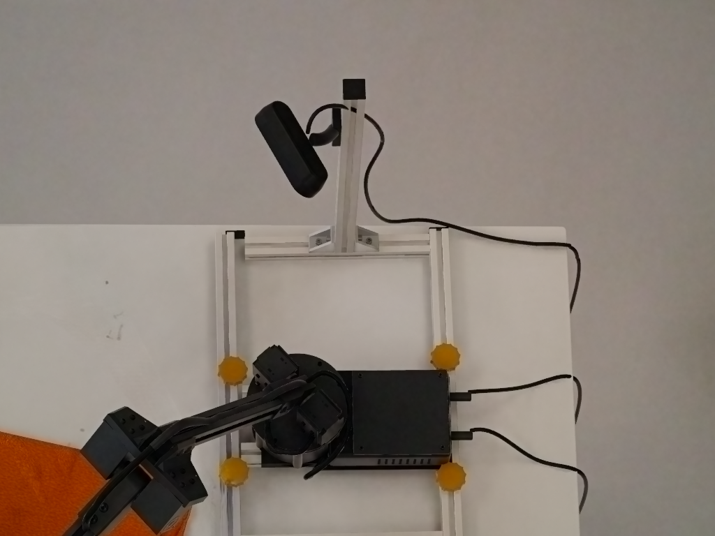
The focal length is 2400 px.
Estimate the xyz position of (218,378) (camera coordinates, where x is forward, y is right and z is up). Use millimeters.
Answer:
(2395, -139, -111)

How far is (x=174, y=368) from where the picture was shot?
2.418 m

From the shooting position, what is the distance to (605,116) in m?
3.340

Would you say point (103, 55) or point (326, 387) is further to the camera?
point (103, 55)

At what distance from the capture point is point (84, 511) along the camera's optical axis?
6.790ft

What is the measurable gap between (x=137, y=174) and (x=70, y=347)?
2.917ft

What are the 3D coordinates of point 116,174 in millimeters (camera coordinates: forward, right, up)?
(3286, -330, 128)

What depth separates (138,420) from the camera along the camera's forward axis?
2078mm

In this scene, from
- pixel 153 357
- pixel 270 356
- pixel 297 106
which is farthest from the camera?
pixel 297 106

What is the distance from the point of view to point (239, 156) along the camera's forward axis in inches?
129.98

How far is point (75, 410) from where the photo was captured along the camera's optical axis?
7.871 ft

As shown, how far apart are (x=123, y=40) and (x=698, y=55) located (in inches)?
31.85

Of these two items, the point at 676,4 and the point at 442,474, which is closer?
the point at 442,474

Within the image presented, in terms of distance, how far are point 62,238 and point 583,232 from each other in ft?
3.333

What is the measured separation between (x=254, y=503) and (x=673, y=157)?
1160 millimetres

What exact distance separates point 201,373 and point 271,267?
0.134 metres

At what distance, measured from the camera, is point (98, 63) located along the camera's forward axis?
3.347m

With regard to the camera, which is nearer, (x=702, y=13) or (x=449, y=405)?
(x=449, y=405)

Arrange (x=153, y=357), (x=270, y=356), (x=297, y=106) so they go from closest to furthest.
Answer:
(x=270, y=356)
(x=153, y=357)
(x=297, y=106)

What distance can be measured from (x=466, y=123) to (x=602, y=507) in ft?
1.886

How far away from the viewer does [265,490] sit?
2.375 m

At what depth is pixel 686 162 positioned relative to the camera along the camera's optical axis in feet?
10.889

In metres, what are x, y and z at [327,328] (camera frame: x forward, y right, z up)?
(2.439, -0.031, -0.061)
